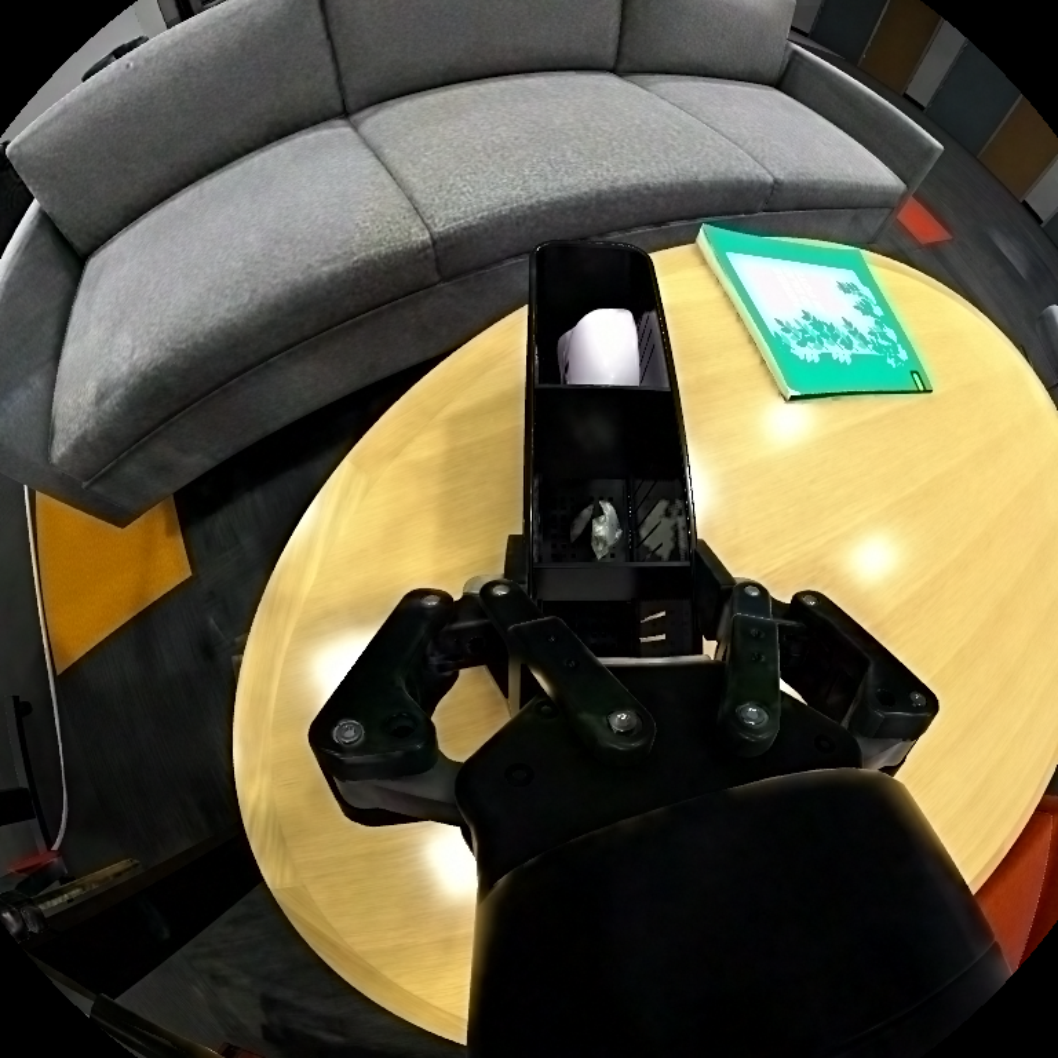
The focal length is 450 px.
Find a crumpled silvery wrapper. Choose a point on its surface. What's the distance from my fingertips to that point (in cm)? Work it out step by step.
Where the fingertips would meet: pixel (604, 552), depth: about 17.2 cm
Crumpled silvery wrapper: pixel (604, 539), depth: about 25.0 cm
Ahead = object depth - fingertip depth = 25.0 - 17.2 = 7.8 cm
Right of the fingertips: about 1.3 cm
Down from the fingertips: about -0.3 cm
Straight-line distance = sqrt(ahead^2 + right^2 + down^2) = sqrt(7.8^2 + 1.3^2 + (-0.3)^2) = 7.9 cm
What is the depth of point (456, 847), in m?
0.221
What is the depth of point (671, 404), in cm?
17.2
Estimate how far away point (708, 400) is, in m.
0.309
